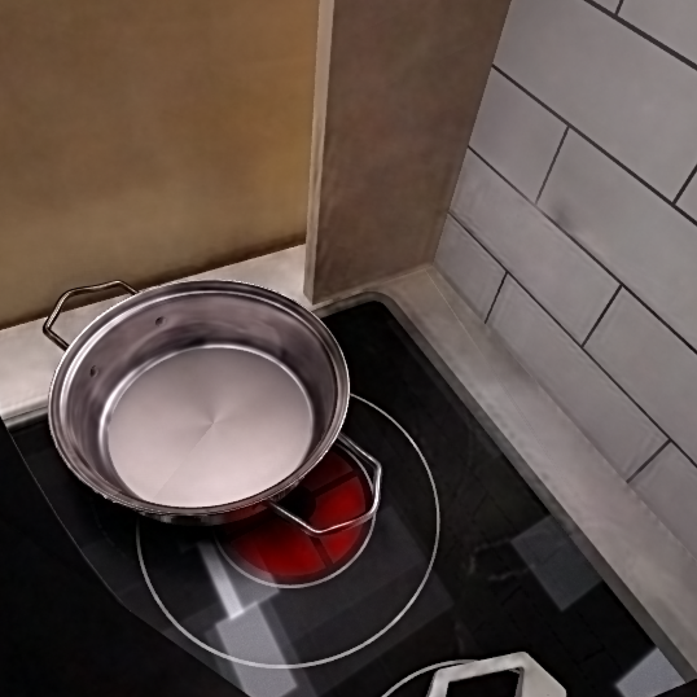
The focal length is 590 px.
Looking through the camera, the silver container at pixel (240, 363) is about 25 centimeters away.
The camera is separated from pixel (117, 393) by 23 centimeters.
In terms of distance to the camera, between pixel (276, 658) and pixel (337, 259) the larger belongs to pixel (337, 259).
